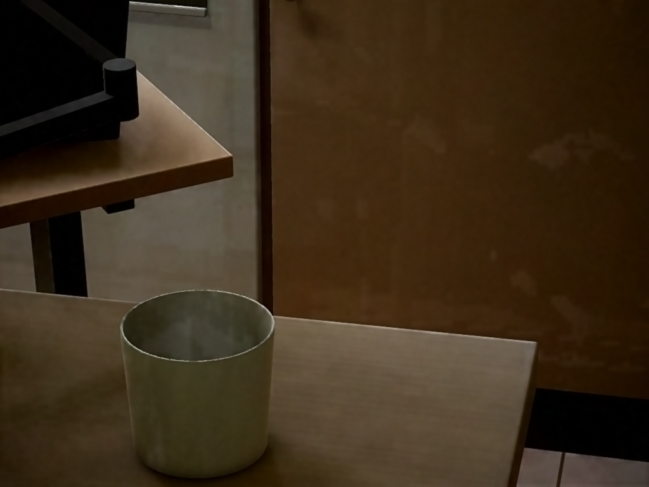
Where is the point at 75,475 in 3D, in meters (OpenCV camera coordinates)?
(-0.199, 0.186, 1.490)

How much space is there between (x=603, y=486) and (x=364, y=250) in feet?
1.848

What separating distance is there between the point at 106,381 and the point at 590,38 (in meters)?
1.449

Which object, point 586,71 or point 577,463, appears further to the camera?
point 577,463

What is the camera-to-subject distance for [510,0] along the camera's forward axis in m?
2.873

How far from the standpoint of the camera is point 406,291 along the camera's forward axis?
312.3 centimetres

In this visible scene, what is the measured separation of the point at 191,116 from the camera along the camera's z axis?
3070 mm

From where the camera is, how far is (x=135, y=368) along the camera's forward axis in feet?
4.798

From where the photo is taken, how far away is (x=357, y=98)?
2.995 meters

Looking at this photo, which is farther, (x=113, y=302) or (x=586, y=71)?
(x=586, y=71)

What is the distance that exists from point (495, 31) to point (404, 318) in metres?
0.535

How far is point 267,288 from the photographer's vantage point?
3.204m

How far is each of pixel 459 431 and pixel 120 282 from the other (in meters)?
1.744

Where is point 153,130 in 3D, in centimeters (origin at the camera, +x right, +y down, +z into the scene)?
(-20.3, -13.3, 220.8)

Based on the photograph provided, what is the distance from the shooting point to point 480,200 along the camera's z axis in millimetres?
3024

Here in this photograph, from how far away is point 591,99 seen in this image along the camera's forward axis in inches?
114.67

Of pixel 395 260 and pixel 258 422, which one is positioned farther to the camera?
pixel 395 260
